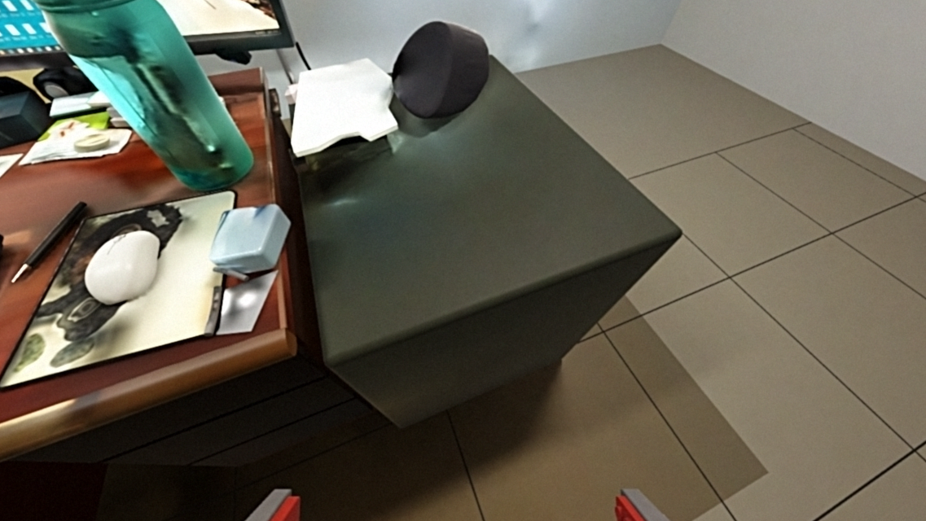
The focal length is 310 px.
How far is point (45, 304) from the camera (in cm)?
36.4
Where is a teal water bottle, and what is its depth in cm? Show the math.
Position in the image: (118, 61)
Opposite edges: (92, 81), (174, 22)
Size in pixels = √((174 − 92)² + (81 − 22)²) = 101 px
Real size ≈ 11.2 cm
Distance = focal length × real size / size in pixels = 310 × 11.2 / 101 = 34.4 cm
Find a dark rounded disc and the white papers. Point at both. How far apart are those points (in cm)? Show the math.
Dark rounded disc: pixel (449, 58), depth ≈ 64.9 cm
White papers: pixel (357, 85), depth ≈ 67.1 cm
Gap across the image ≈ 20.7 cm
Depth gap = 67.1 − 64.9 = 2.2 cm
Total distance = √(gap across the image² + depth gap²) = √(20.7² + 2.2²) = 20.8 cm
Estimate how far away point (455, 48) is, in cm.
66.9
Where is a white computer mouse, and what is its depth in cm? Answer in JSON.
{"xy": [104, 278], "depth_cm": 35.2}
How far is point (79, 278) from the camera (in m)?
0.386
